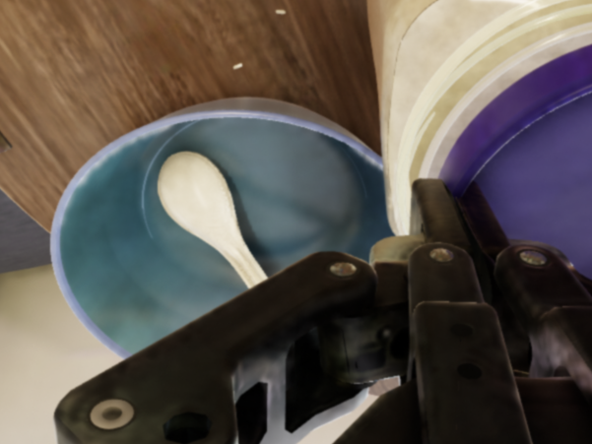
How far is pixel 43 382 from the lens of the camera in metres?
1.174

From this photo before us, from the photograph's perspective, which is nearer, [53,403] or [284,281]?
[284,281]

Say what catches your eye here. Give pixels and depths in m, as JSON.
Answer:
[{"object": "beige spoon", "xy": [200, 206], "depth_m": 0.341}]

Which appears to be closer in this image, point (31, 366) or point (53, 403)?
point (53, 403)

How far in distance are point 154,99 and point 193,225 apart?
64 millimetres

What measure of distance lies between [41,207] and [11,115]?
0.187ft

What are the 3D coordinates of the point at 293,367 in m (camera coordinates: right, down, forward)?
(-0.001, 0.026, 0.123)

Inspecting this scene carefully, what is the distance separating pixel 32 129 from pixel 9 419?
92.3cm

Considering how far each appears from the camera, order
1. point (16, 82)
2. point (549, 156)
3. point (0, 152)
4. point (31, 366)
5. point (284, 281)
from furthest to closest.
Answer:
point (31, 366)
point (0, 152)
point (16, 82)
point (549, 156)
point (284, 281)

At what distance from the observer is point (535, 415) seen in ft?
0.290

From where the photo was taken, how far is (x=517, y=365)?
0.126m

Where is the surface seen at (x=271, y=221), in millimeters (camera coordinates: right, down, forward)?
(-13, -1, 378)

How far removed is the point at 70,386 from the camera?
3.779 feet

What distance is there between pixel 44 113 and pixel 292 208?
5.22 inches

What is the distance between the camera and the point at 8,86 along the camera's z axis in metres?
0.333

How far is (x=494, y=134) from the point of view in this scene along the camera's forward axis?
145 millimetres

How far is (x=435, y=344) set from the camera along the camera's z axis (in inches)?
3.59

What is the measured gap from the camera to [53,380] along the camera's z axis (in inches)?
46.15
